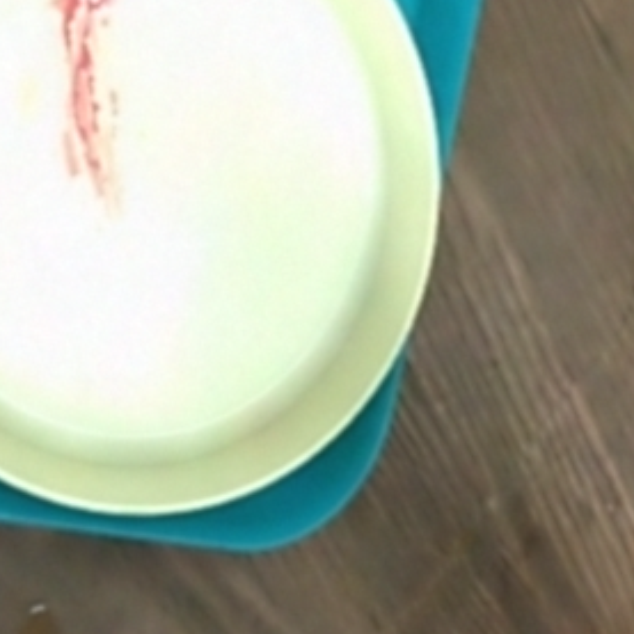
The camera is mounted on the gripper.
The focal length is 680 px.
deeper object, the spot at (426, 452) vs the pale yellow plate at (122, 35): The spot at (426, 452)
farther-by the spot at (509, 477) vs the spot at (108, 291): 130mm
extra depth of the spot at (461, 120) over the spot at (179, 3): 93mm
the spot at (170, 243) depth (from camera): 192mm
